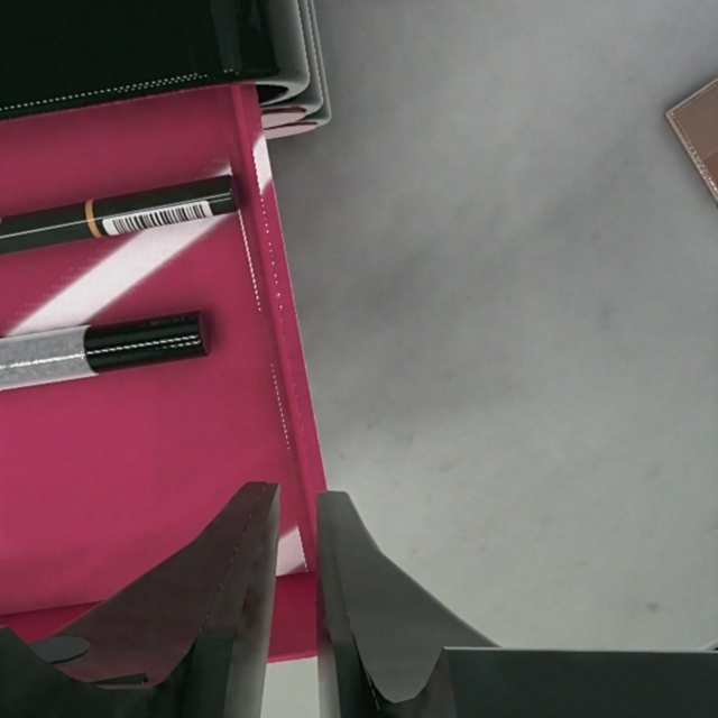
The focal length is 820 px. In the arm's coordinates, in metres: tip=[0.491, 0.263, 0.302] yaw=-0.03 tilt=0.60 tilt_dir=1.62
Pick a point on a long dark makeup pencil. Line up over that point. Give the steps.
Long dark makeup pencil: pixel (108, 214)
Where the gripper would land: (341, 294)
Error right in the image: about -0.061 m
Error up in the image: about 0.039 m
Image right, in the arm's axes = (cos(yaw), sin(yaw)) = (cos(-0.03), sin(-0.03)) = (1.000, -0.030)
Image up, in the arm's axes = (-sin(yaw), cos(yaw)) = (0.030, 1.000)
Move = error right * image right + error up * image up = -0.061 * (1.000, -0.030) + 0.039 * (0.030, 1.000) = (-0.060, 0.041) m
Target = tip + move = (0.491, 0.263) + (-0.060, 0.041) = (0.431, 0.304) m
Distance to move = sqrt((-0.060)^2 + 0.041^2) = 0.073 m
Lined up before the move (within 0.02 m)? 0.073 >= 0.02, so no
